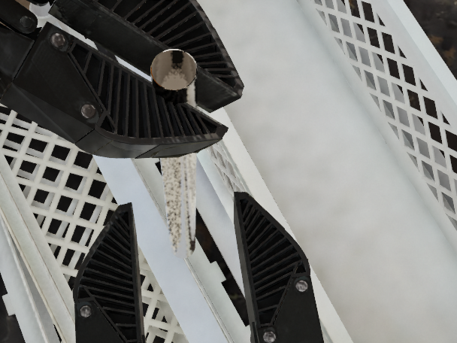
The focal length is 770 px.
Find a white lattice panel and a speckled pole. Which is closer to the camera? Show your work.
White lattice panel: pixel (15, 199), depth ≈ 56.8 cm
Speckled pole: pixel (180, 202), depth ≈ 36.4 cm
Comparison: 36.4 < 56.8
Answer: speckled pole
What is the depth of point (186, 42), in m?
0.26
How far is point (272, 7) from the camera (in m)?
0.61
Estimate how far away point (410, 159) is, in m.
0.55
